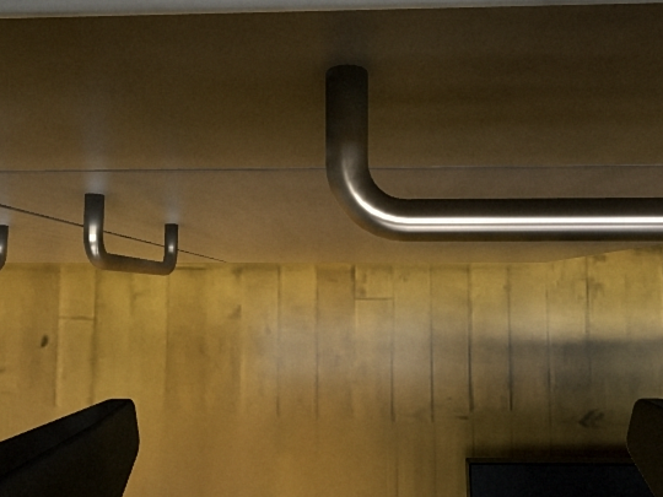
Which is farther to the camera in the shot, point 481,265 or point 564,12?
point 481,265

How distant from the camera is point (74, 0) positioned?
1.8 cm

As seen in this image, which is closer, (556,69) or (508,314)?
(556,69)

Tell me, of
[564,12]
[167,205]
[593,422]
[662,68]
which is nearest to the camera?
[564,12]

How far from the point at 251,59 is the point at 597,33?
5.8 centimetres

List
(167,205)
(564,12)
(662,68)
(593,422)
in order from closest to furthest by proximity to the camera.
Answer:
(564,12), (662,68), (167,205), (593,422)

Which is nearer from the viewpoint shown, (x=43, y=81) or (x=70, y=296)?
(x=43, y=81)

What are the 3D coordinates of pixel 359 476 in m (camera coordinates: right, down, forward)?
(0.041, 0.343, 0.816)

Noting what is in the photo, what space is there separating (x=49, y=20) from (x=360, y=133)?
0.174 feet

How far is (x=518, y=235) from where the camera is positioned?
3.84 inches

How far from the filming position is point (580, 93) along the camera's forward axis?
0.115m

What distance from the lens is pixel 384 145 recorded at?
0.154 metres

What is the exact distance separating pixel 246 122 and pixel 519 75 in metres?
0.063

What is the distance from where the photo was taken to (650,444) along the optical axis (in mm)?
90

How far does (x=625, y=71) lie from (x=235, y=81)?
0.074m

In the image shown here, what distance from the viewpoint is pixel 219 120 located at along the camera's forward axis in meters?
0.132

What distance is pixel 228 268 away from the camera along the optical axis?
2.786ft

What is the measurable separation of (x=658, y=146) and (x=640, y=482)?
729 millimetres

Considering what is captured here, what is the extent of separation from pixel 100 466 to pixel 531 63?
0.098 metres

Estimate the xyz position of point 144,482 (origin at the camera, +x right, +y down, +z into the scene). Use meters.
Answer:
(-0.287, 0.359, 0.826)

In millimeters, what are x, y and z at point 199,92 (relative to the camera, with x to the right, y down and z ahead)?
(-28, -33, 114)

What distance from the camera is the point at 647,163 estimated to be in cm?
17.7

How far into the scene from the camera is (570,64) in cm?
10.0
